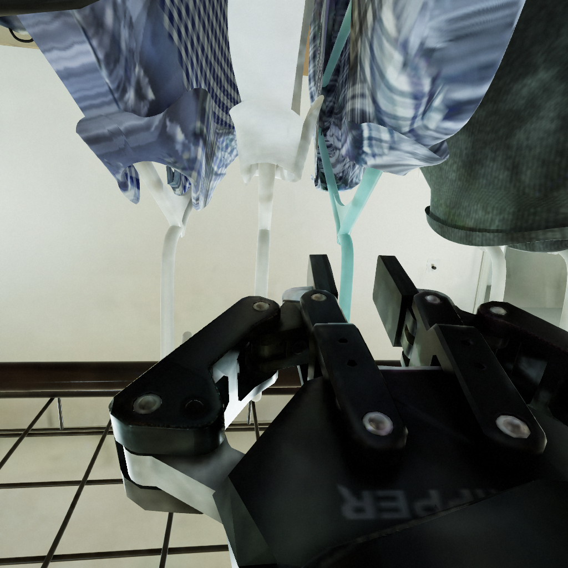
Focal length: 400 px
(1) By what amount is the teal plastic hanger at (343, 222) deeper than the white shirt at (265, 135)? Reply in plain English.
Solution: The teal plastic hanger at (343, 222) is 91 mm farther back.
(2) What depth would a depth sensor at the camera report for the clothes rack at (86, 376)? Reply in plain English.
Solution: Looks like 223 mm.
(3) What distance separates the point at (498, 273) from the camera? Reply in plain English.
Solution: About 224 mm from the camera.
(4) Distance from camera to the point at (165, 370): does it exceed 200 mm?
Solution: no
